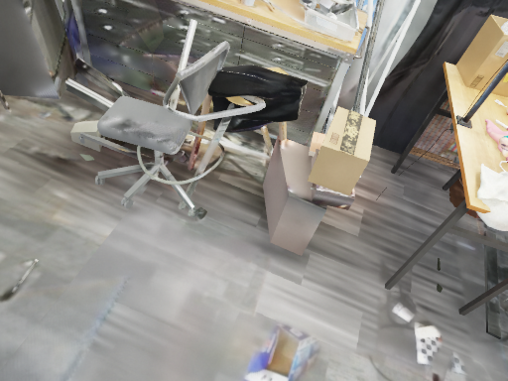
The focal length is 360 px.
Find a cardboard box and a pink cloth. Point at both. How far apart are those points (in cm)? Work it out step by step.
Cardboard box: pixel (343, 136), depth ≈ 165.5 cm
Pink cloth: pixel (491, 132), depth ≈ 174.4 cm
Gap across the image ≈ 74.2 cm
Depth gap = 174.4 − 165.5 = 8.9 cm
Distance = √(gap across the image² + depth gap²) = √(74.2² + 8.9²) = 74.7 cm
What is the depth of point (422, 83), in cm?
250.5
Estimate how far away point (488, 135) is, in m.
1.770
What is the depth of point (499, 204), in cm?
141.2
